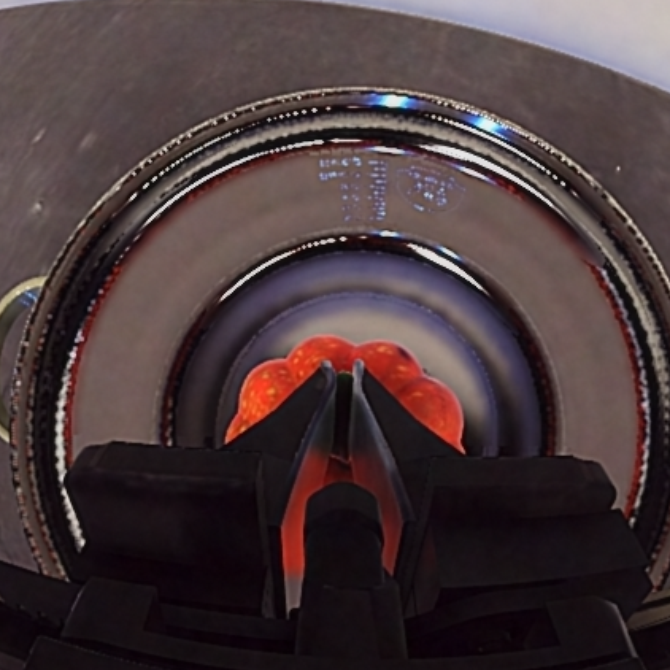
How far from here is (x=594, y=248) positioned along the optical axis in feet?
0.488

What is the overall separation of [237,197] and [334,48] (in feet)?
0.767

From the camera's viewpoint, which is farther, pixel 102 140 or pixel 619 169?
pixel 102 140

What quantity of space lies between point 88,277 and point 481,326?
0.176m

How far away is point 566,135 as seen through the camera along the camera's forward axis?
11.86 inches

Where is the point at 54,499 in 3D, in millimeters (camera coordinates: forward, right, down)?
(140, -97, 58)

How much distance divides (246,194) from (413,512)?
15.3cm

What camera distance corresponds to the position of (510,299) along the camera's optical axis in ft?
0.720

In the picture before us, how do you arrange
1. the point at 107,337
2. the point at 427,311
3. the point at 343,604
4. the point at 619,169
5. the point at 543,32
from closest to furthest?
1. the point at 343,604
2. the point at 107,337
3. the point at 427,311
4. the point at 619,169
5. the point at 543,32

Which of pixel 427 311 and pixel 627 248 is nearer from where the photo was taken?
pixel 627 248

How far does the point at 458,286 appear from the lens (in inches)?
9.10

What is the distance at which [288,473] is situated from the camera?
78 millimetres

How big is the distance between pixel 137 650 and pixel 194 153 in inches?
6.71

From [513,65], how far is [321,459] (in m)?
0.354

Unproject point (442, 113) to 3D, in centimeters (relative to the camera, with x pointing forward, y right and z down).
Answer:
(16.1, 4.0, -8.2)

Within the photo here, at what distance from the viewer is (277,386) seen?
0.141 meters

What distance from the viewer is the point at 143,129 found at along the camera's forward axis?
0.330m

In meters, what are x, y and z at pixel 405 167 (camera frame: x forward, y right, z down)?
(0.178, 0.028, -0.066)

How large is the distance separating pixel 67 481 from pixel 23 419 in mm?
117

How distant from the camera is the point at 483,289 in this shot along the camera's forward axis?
0.748ft

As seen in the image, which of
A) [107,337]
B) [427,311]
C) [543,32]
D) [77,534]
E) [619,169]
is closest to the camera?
[77,534]

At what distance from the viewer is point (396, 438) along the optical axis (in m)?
0.089
